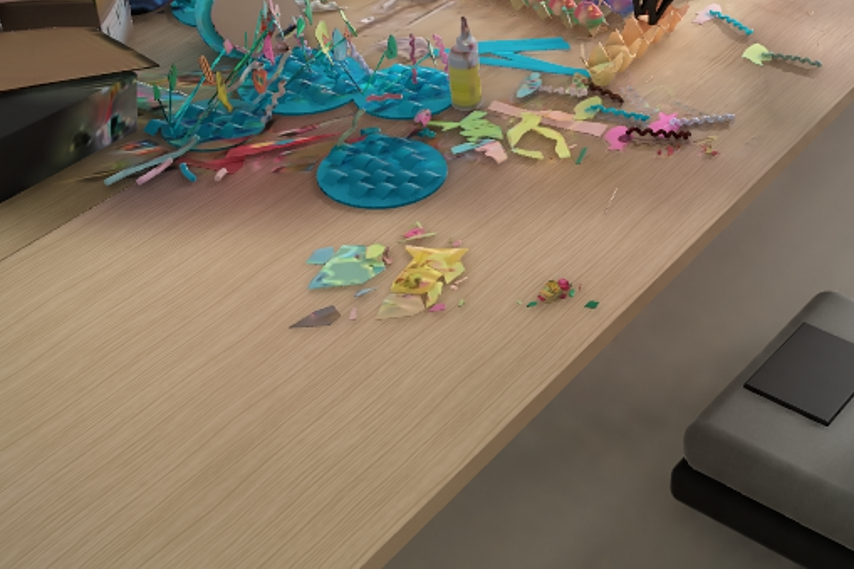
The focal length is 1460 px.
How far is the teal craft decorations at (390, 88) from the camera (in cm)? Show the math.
Actual size ≈ 11.2 cm
Opposite edges: (388, 119), (394, 38)
Apparent size = √((394 − 388)² + (119 − 38)²) = 81 px
Distance = focal length × actual size / apparent size = 1460 × 11.2 / 81 = 201.9 cm
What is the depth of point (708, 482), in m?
2.224
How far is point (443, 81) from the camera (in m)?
2.011
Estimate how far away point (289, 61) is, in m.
2.043
